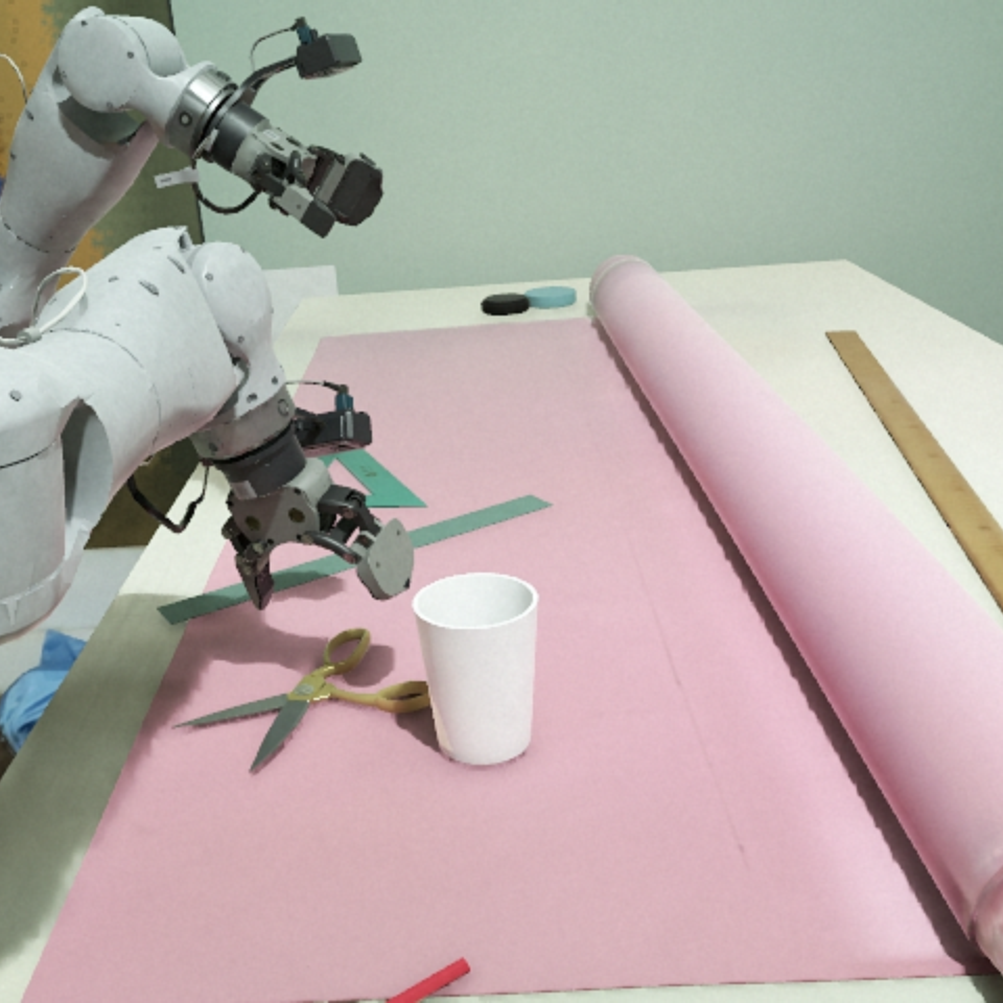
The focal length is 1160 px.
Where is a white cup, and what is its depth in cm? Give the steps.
Position in the image: (471, 638)
Opposite edges: (475, 572), (475, 764)
Span in pixels = 764 - 572 = 192 px
True span ~ 13.0 cm
Depth = focal length * true span / span in pixels = 1160 * 13.0 / 192 = 78.5 cm
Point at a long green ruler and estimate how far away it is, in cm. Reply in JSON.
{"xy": [498, 512], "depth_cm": 119.9}
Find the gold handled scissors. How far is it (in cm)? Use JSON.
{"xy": [293, 709], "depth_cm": 85.6}
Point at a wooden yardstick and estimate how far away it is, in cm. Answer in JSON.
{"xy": [958, 500], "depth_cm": 114.0}
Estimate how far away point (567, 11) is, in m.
2.206
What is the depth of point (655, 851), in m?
0.690
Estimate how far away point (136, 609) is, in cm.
106.4
